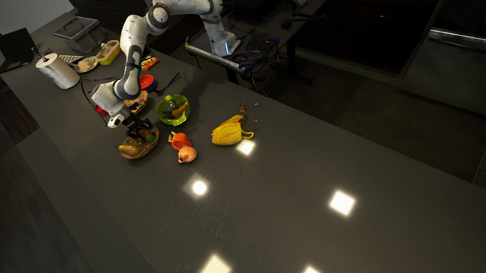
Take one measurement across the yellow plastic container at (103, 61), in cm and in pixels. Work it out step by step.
Physical size ≈ 23.4 cm
Opposite edges: (100, 63), (118, 41)
Size in pixels = √((118 − 100)² + (63 − 41)²) = 28 px
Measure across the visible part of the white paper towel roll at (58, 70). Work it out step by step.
Physical size ≈ 16.3 cm
Opposite edges: (51, 79), (65, 62)
Size in pixels = √((65 − 51)² + (79 − 62)²) = 22 px
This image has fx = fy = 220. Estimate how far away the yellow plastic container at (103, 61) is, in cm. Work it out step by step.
Distance from the camera = focal length × physical size / size in pixels = 220 × 23.4 / 28 = 183.9 cm
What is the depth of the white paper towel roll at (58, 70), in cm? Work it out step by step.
Distance from the camera = focal length × physical size / size in pixels = 220 × 16.3 / 22 = 163.0 cm
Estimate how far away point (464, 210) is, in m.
0.780
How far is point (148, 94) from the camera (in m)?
1.474
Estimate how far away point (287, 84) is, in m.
2.544
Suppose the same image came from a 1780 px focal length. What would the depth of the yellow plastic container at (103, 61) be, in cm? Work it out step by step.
Distance from the camera = focal length × physical size / size in pixels = 1780 × 23.4 / 28 = 1487.6 cm
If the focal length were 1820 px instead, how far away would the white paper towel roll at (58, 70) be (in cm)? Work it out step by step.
Distance from the camera = focal length × physical size / size in pixels = 1820 × 16.3 / 22 = 1348.5 cm
